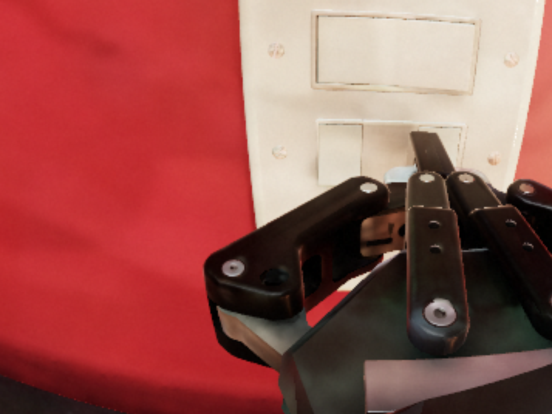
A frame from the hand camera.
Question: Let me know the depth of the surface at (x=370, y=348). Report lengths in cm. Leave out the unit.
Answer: 7.5

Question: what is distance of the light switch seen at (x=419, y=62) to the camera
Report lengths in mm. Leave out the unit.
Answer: 149

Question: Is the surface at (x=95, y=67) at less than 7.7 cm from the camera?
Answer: No

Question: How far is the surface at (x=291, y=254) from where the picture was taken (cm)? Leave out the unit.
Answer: 9.6

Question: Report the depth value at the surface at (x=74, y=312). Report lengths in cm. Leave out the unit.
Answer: 29.6

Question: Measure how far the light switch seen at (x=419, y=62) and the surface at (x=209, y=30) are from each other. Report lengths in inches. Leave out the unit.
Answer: 3.4

